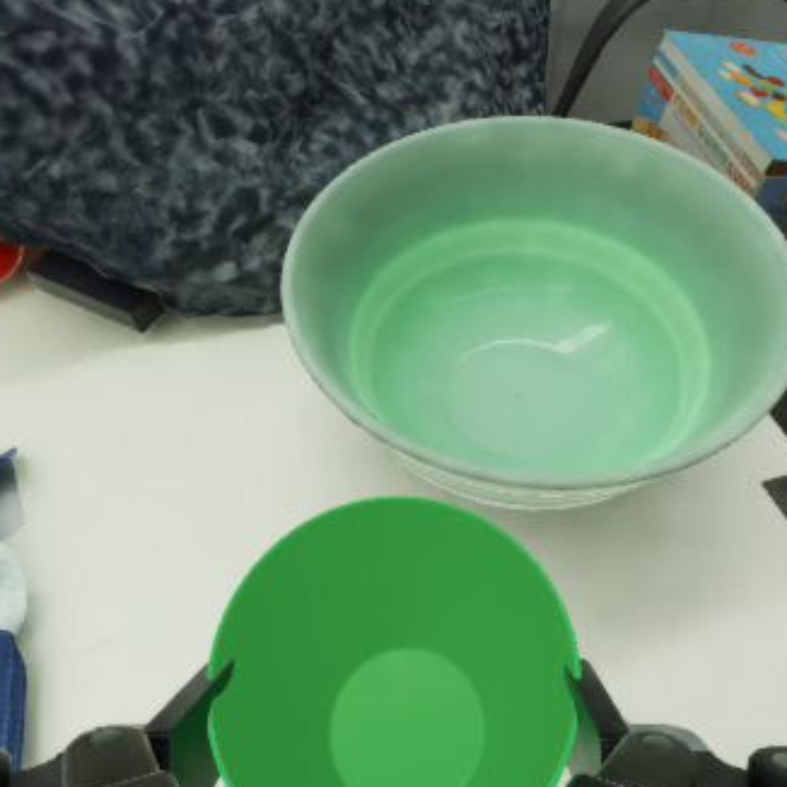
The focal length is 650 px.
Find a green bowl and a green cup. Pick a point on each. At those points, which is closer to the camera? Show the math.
Green bowl: pixel (541, 331), depth ≈ 29.3 cm
Green cup: pixel (358, 669), depth ≈ 20.8 cm
Comparison: 20.8 < 29.3
Answer: green cup
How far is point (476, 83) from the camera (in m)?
0.34
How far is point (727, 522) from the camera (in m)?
0.25
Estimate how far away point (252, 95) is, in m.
0.29
